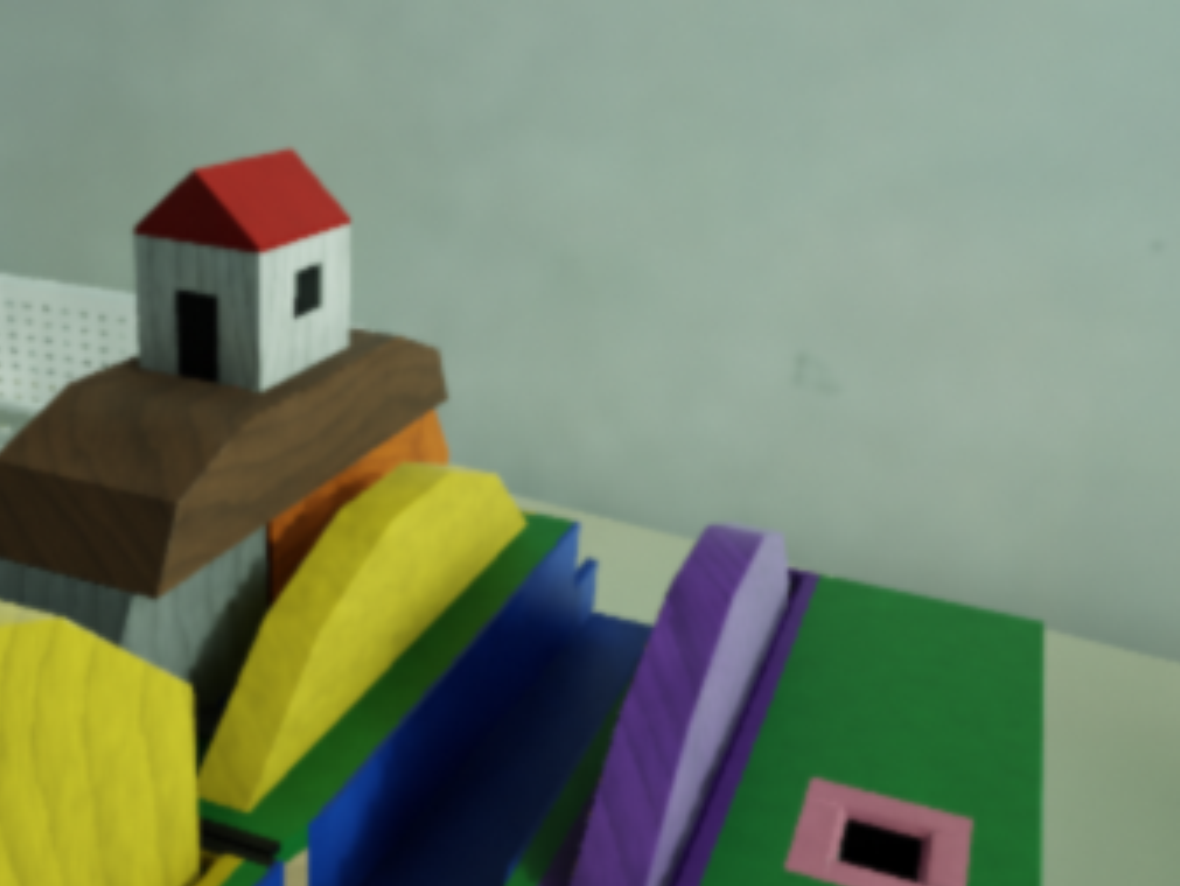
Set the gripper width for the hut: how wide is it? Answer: 37 millimetres
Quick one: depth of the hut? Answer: 211 millimetres
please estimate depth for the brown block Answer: 187 millimetres
